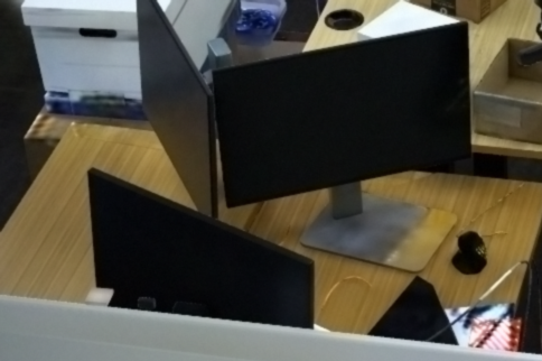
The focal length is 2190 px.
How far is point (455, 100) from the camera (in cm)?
448.2
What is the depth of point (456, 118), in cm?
451.0
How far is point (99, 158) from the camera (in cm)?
484.2
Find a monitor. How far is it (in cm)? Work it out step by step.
Position in the image: (353, 90)
Opposite edges: (222, 171), (471, 143)
Size in the image = sqrt((471 - 222)**2 + (171 - 143)**2) = 251 px
True size ~ 52.7 cm
Depth = focal length * true size / size in the image = 2190 * 52.7 / 251 = 459.8 cm
